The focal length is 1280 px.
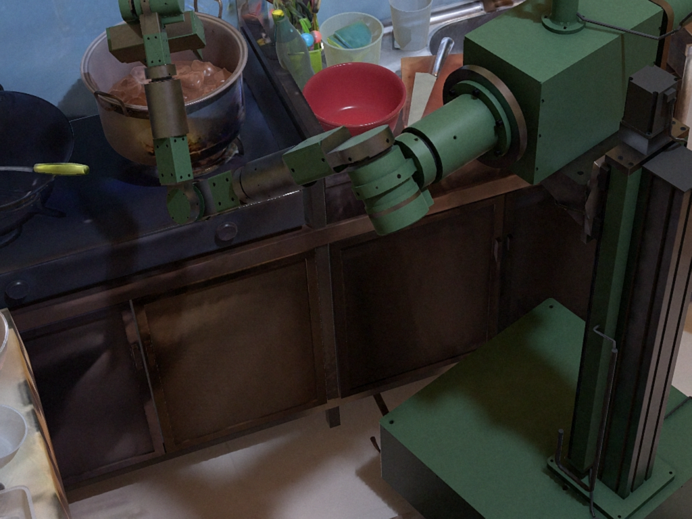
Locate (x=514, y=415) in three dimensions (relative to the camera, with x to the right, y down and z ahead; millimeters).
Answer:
(342, 317, 2598)

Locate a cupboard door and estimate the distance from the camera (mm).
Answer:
(196,366), 2594 mm

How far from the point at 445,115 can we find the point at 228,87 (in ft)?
1.831

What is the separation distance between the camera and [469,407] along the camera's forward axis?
261.7 centimetres

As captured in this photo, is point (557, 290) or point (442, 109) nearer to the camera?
point (442, 109)

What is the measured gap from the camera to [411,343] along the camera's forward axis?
2.790 meters

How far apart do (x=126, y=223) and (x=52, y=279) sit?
0.167 metres

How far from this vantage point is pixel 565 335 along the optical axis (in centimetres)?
274.3

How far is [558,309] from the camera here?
2.796m

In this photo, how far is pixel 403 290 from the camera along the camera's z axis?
2.664m

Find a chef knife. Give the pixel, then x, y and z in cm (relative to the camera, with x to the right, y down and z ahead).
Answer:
(422,94), at (14.5, -31.6, 244.7)

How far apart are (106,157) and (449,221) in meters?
0.689

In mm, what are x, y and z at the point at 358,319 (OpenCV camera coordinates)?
(26, 126, 2675)

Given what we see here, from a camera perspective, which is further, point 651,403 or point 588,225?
point 651,403

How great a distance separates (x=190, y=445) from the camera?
2746mm

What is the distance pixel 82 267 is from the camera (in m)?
2.316

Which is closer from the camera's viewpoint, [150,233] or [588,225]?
[588,225]

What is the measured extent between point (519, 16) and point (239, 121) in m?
0.634

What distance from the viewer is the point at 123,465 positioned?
2.712 metres
